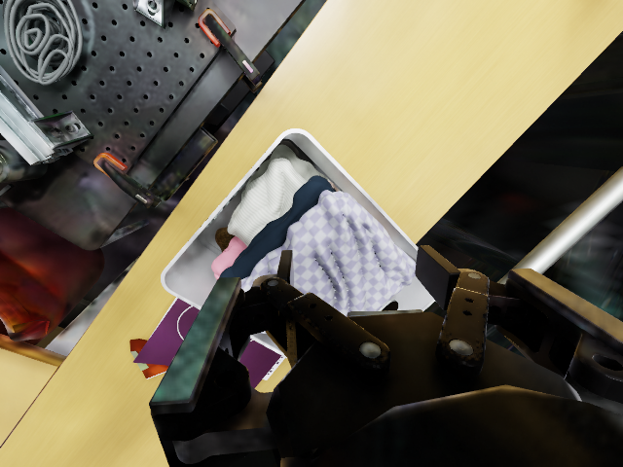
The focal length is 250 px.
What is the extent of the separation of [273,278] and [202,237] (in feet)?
1.383

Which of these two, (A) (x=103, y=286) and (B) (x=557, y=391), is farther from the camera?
(A) (x=103, y=286)

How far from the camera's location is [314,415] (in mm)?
61

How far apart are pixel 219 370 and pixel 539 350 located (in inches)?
4.74

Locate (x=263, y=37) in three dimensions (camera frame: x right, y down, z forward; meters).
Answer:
(-0.074, -0.301, 0.386)

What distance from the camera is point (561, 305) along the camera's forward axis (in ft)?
0.298

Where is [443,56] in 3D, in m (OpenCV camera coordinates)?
(0.240, -0.321, 0.457)

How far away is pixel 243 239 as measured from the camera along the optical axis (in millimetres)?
391

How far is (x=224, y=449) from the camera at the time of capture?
0.219 feet

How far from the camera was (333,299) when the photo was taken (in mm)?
380

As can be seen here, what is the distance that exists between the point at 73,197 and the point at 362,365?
549mm

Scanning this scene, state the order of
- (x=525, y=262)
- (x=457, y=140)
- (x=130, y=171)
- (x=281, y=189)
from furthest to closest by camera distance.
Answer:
(x=457, y=140)
(x=525, y=262)
(x=130, y=171)
(x=281, y=189)

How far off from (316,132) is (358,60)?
137 millimetres

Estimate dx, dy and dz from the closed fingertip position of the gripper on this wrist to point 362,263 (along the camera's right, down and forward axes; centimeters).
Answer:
(4.8, 2.9, 20.0)

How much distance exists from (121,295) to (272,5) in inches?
22.97

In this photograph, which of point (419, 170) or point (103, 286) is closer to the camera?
point (419, 170)

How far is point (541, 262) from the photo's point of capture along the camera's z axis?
0.440m

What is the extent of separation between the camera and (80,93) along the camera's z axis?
363mm

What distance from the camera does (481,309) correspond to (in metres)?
0.087

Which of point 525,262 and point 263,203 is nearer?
point 263,203

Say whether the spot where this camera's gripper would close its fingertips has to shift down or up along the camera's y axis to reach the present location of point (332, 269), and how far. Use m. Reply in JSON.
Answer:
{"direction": "down", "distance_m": 0.036}

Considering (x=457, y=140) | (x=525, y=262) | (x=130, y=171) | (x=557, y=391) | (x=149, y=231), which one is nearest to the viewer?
(x=557, y=391)

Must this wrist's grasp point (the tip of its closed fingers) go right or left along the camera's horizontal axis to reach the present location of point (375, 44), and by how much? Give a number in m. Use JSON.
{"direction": "right", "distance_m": 0.081}

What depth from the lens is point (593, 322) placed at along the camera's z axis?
81 millimetres

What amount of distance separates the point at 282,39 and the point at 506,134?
36.37 inches

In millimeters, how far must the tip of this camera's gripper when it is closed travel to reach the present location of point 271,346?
319

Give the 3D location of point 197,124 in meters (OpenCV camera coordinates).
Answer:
(-0.187, -0.179, 0.412)
